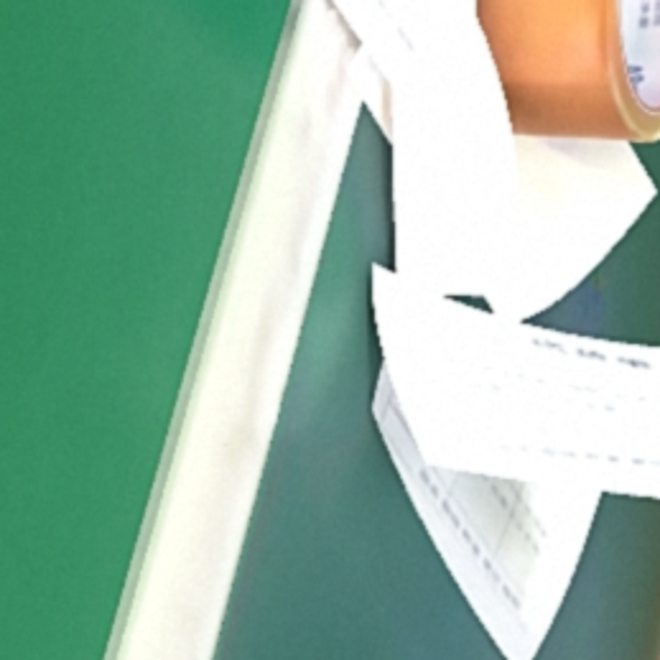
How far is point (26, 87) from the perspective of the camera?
402mm

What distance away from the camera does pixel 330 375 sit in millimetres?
539

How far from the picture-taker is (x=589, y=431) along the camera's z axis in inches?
21.44

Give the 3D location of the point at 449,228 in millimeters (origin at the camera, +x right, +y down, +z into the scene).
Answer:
(42, -36, 576)

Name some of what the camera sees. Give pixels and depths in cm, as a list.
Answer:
- white papers (452,408): 54.8 cm

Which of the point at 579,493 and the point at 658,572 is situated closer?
the point at 579,493

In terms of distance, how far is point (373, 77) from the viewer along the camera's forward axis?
540 millimetres

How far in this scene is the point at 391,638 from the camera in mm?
597

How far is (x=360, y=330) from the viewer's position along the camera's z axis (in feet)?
1.815

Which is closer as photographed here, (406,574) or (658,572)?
(406,574)

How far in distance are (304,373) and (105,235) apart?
0.110 m

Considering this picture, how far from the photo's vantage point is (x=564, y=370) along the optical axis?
559mm

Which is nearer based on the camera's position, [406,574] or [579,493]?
[406,574]

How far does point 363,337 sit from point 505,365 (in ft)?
0.161

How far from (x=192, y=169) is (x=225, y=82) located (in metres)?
0.030

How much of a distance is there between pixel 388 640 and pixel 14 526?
0.702 feet

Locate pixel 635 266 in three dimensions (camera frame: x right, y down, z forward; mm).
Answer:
(144, -31, 773)

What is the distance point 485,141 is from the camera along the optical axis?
1.905 ft
